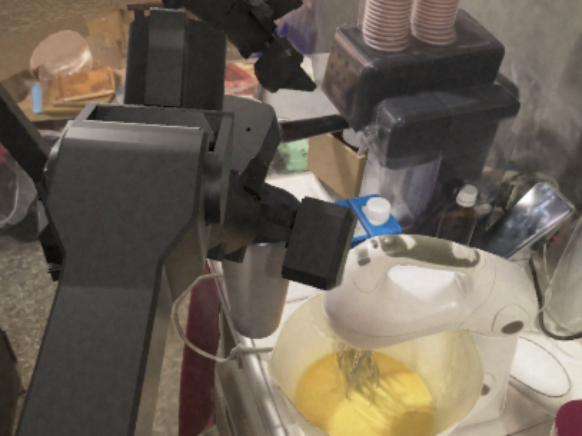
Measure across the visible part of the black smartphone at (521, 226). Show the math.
Actual size ≈ 7.5 cm
Edge pixels: (507, 211), (541, 246)
Size in pixels = sqrt((541 - 507)^2 + (246 - 211)^2) = 49 px
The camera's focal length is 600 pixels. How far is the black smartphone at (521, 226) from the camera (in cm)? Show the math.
Distance from the camera = focal length * actual size / size in pixels = 600 * 7.5 / 49 = 91.8 cm
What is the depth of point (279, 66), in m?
0.732
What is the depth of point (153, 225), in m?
0.244
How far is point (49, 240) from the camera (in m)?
0.828
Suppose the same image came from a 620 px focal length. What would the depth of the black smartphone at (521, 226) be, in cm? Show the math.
Distance from the camera = focal length * actual size / size in pixels = 620 * 7.5 / 49 = 94.9 cm
